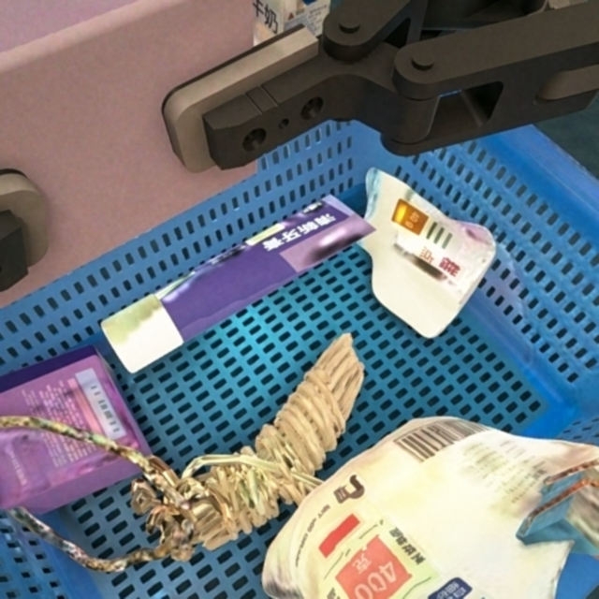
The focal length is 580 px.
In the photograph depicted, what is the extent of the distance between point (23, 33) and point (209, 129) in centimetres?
3.9

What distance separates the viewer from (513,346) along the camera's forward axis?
1.161 ft

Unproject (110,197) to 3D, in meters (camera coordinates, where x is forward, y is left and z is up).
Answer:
(0.136, 0.044, 0.024)

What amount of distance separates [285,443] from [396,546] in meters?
0.089

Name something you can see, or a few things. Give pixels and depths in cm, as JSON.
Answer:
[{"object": "blue basket", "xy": [580, 213], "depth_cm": 28.9}, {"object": "white snack packet", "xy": [433, 266], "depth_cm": 33.6}]

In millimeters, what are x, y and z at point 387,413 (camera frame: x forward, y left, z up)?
(332, -51, -65)

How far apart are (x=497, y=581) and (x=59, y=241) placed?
155mm

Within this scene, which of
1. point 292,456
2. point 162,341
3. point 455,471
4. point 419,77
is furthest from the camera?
point 162,341

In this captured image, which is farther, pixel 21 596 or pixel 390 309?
pixel 390 309

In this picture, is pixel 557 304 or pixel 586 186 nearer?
pixel 586 186

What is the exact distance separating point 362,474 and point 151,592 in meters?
0.134

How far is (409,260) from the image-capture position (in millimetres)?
343

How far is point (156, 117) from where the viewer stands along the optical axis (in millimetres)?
126

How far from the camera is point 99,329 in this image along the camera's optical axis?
33.6 centimetres

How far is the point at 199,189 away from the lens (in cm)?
15.5

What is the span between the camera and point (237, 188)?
1.092 ft

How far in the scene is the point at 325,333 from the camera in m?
0.354

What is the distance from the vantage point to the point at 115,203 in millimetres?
138
